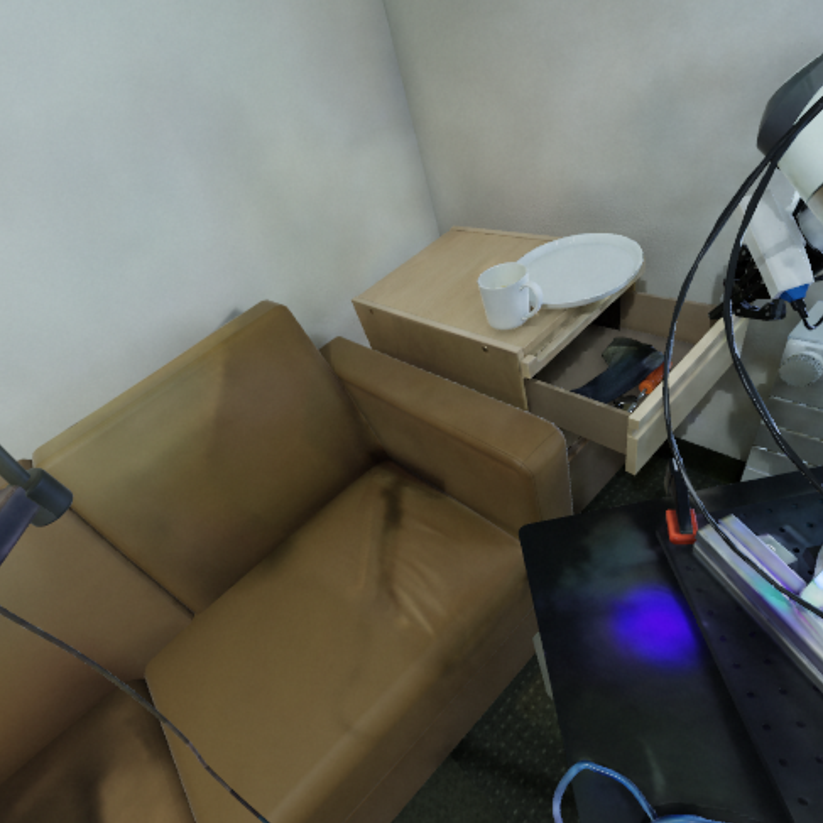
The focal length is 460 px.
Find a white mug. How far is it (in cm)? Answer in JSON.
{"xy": [507, 306], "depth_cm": 85.3}
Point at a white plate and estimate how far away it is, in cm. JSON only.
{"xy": [588, 259], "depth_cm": 97.1}
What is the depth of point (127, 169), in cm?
95.1
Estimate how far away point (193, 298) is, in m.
1.130
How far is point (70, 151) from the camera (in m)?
0.886
